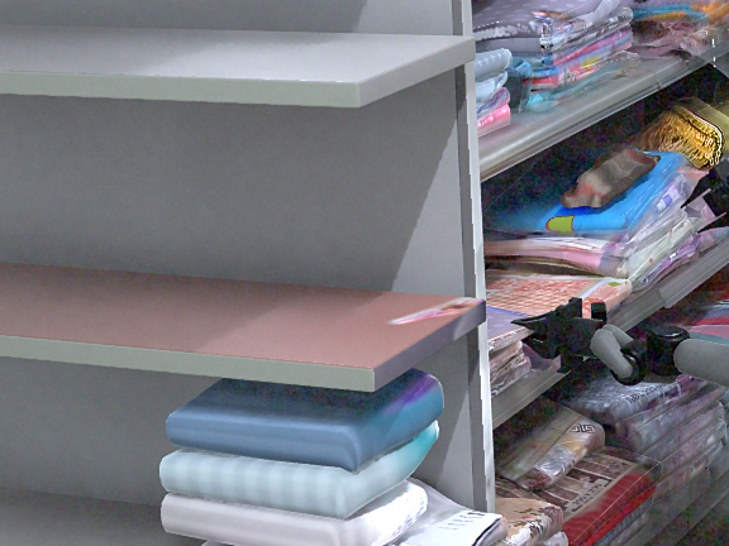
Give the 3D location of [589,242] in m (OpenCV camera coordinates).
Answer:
(0.375, -0.052, 4.259)

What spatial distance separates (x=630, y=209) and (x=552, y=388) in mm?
330

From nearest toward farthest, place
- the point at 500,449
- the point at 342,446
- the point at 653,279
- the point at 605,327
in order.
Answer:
the point at 342,446, the point at 605,327, the point at 500,449, the point at 653,279

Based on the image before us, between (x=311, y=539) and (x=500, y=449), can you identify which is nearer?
(x=311, y=539)

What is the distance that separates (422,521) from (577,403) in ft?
2.613

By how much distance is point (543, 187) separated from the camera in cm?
437.1

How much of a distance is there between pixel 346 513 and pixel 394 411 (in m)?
0.146

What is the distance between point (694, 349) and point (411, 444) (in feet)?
1.690

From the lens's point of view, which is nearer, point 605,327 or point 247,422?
point 247,422

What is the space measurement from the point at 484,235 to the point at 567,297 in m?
0.260

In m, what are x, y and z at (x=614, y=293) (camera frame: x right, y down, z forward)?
(0.408, 0.034, 4.164)

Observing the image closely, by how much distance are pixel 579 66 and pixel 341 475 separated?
1079 millimetres

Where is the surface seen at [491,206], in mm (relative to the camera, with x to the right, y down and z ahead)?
(217, -113, 4350)

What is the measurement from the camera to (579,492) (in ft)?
13.267

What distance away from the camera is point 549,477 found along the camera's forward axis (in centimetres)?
403.8

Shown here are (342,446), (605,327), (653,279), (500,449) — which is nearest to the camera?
(342,446)

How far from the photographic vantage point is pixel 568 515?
396.5 centimetres

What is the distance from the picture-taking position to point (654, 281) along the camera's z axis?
437.7 centimetres

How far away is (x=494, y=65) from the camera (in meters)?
3.796

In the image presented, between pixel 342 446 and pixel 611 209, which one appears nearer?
pixel 342 446

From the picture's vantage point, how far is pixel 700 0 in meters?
4.329

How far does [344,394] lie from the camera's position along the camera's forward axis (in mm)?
3321

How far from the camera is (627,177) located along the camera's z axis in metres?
4.326
